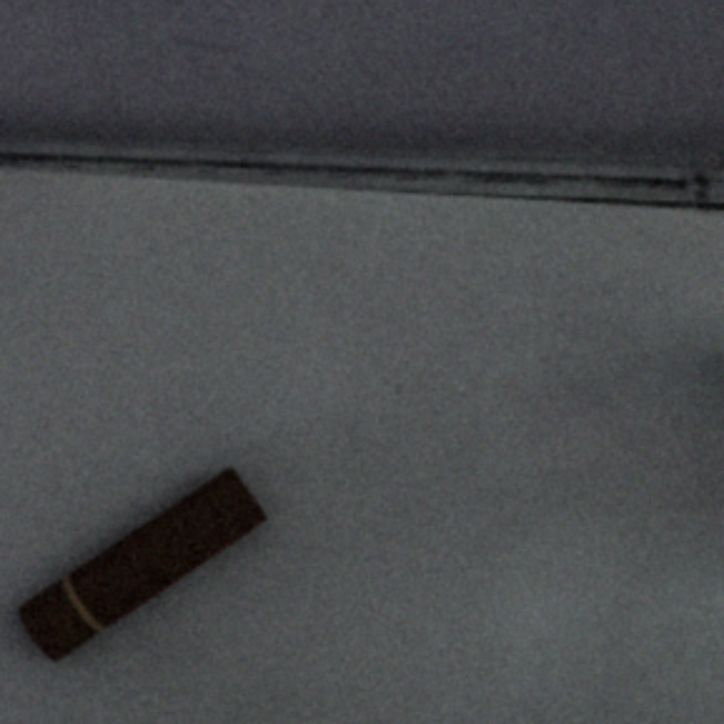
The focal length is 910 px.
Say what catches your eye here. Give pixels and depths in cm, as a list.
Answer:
- log (101, 607): 57.9 cm

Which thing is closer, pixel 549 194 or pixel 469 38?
pixel 469 38

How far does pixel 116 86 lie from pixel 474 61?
0.248 m

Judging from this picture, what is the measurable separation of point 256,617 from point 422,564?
12.3 cm

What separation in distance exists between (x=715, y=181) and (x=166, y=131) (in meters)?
0.438

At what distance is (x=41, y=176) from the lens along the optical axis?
2.300 ft

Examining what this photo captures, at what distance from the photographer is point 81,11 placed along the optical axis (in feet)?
1.912

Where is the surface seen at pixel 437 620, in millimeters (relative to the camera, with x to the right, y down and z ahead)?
(53, 183, 630)

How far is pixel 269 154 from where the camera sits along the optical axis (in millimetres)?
737

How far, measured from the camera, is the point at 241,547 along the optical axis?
636mm

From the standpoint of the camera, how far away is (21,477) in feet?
2.101

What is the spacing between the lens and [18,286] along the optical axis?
2.223 ft

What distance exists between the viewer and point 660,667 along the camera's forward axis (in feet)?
2.067

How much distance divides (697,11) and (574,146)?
0.562 feet

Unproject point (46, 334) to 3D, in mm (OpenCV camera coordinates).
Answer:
(-229, -19, 669)

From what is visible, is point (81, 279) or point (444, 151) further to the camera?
point (444, 151)

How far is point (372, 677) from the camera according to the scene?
0.617 m

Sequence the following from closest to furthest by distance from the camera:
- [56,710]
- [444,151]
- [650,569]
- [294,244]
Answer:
[56,710] < [650,569] < [294,244] < [444,151]
